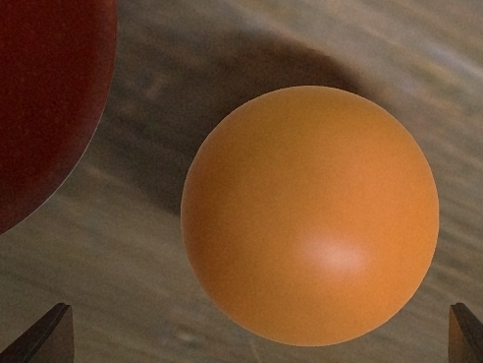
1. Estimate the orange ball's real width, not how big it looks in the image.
71 mm
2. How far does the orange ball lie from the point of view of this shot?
225 mm
